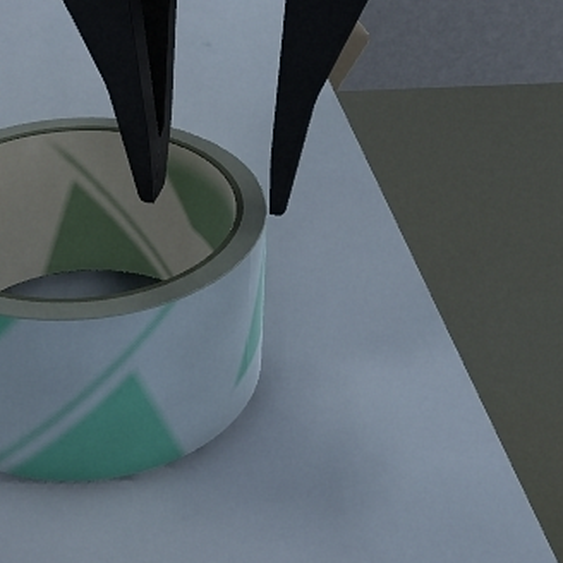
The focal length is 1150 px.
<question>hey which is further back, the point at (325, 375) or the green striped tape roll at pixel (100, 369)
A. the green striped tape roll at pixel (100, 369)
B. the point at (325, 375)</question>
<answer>B</answer>
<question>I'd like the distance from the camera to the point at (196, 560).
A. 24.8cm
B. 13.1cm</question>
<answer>A</answer>
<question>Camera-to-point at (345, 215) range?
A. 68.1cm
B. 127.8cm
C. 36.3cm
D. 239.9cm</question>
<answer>C</answer>
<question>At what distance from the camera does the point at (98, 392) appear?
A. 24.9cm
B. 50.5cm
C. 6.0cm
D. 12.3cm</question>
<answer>A</answer>
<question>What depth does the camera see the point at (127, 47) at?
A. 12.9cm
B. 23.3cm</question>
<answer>B</answer>
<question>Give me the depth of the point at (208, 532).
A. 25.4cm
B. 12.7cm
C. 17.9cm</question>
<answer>A</answer>
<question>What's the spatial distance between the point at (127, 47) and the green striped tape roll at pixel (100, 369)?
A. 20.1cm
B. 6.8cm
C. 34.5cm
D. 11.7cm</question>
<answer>B</answer>
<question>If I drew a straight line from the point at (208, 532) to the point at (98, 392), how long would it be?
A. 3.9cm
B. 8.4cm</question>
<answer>A</answer>
